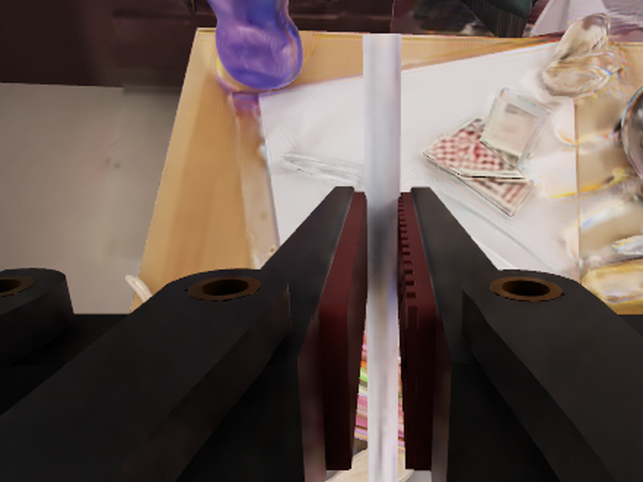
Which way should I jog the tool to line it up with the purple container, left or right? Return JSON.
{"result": "left"}
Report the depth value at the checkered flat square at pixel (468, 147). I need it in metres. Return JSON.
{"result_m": 0.432}
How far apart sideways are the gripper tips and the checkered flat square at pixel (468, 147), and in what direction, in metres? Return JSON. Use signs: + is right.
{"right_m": 0.065}
